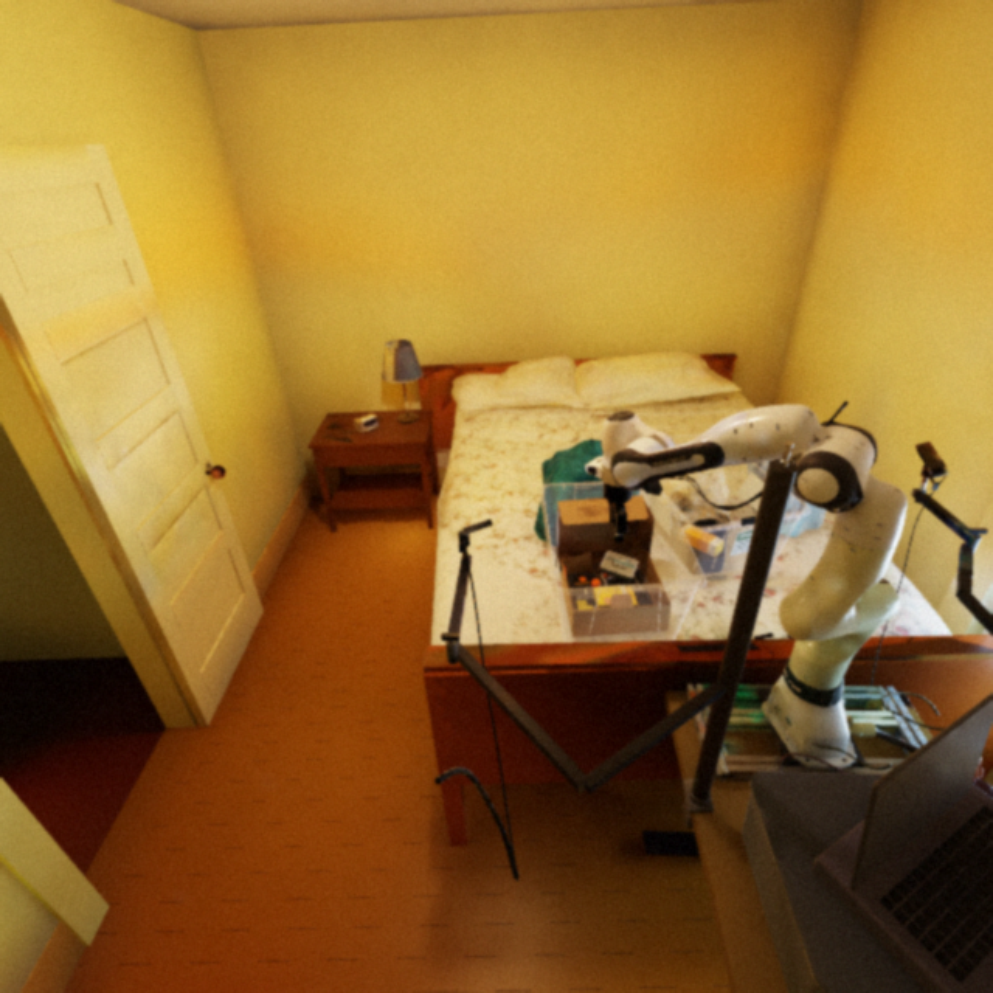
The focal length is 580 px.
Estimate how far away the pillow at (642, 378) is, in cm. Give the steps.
True size ~ 75.3 cm
Edges: (575, 386), (713, 371)
Size in pixels = sqrt((713 - 575)**2 + (386 - 371)**2) = 139 px
Depth = focal length * true size / size in pixels = 580 * 75.3 / 139 = 314.2 cm
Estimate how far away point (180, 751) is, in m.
2.273
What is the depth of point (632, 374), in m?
2.970
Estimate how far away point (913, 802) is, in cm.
89.9
